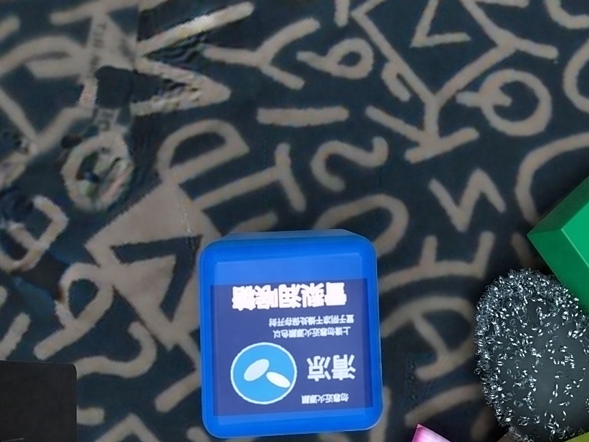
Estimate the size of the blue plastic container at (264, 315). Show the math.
True size ≈ 5.7 cm
Edges: (284, 230), (293, 434)
Size in the image = sqrt((293 - 284)^2 + (434 - 230)^2) = 204 px
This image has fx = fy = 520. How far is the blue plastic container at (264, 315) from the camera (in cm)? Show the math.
Depth = focal length * true size / size in the image = 520 * 5.7 / 204 = 14.5 cm
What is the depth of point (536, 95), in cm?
21.5
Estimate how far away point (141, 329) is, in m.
0.201
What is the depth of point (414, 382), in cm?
20.5
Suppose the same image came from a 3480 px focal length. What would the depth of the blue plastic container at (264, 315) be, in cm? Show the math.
Depth = focal length * true size / size in the image = 3480 * 5.7 / 204 = 97.2 cm
